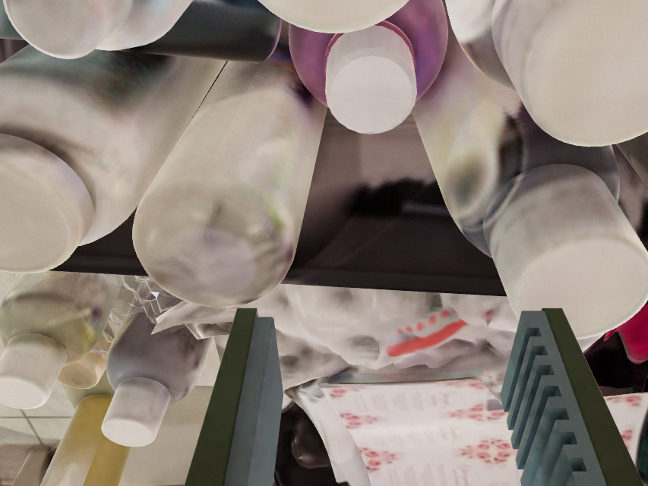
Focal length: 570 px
Sideways adjustment for the grey bottle at (179, 359)?
[A] left: 112 millimeters
[B] right: 112 millimeters
Answer: A
Sideways adjustment for the spot at pixel (430, 43)?
Answer: Right: 19 millimeters
Sideways adjustment for the spot at pixel (147, 426)?
[A] left: 122 millimeters
[B] right: 122 millimeters
Answer: A
Along the gripper's pointing direction, how far is the fingertip plane from the spot at pixel (147, 426)?
[A] 58 millimeters
[B] 112 millimeters
[C] 216 millimeters
Answer: B
